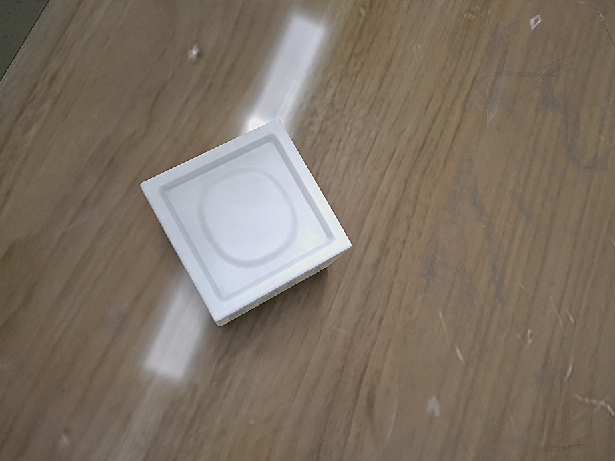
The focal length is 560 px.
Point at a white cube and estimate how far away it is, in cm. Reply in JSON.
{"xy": [250, 249], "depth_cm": 19.0}
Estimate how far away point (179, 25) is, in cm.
25.5
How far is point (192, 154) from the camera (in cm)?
24.5
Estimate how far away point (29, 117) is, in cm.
23.5
